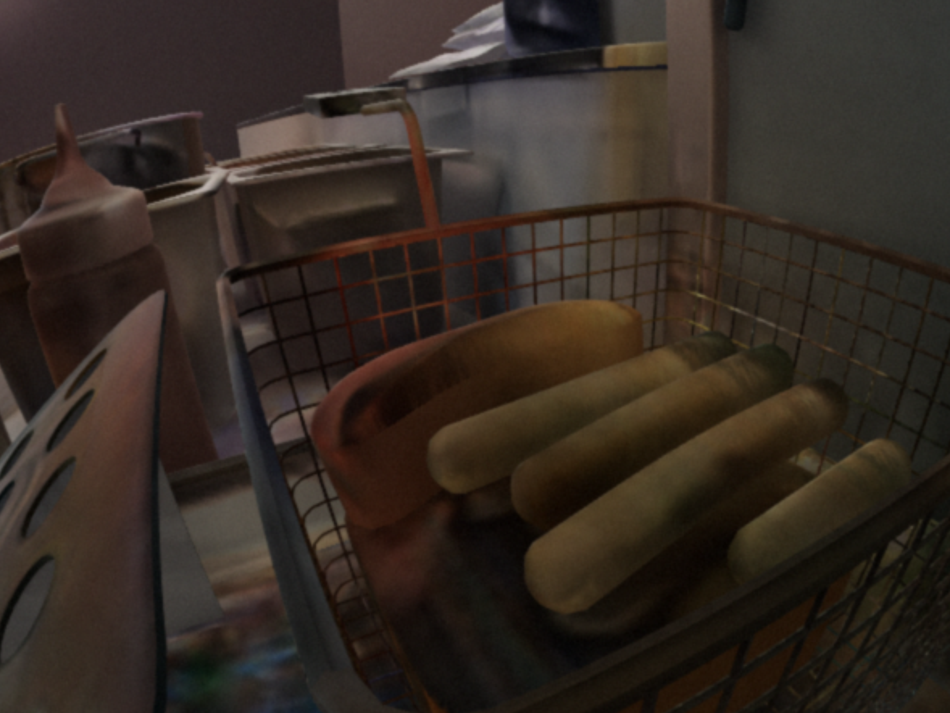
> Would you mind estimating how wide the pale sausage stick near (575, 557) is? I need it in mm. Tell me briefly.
The pale sausage stick near (575, 557): about 18 millimeters.
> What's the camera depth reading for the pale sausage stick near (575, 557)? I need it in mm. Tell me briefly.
Maybe 121 millimeters.
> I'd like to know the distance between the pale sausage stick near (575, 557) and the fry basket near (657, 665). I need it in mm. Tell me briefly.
About 77 millimeters apart.
